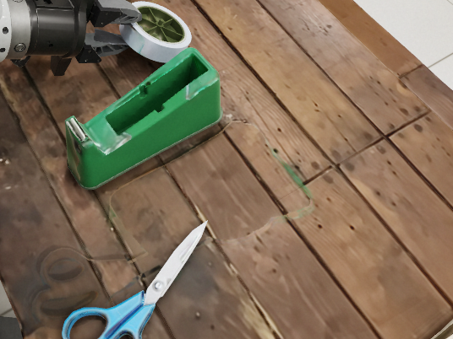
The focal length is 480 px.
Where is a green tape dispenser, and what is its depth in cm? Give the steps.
Location: (159, 120)
Edges: (67, 165), (219, 75)
Apparent span = sqrt((219 - 67)^2 + (165 - 75)^2) = 177 px
Actual span ≈ 20.7 cm
Depth = focal length * actual span / apparent span = 480 * 20.7 / 177 = 56.1 cm
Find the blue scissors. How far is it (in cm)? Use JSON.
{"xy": [118, 325], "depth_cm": 49.1}
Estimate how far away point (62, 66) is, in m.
0.613
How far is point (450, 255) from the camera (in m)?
0.571
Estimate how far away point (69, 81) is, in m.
0.667
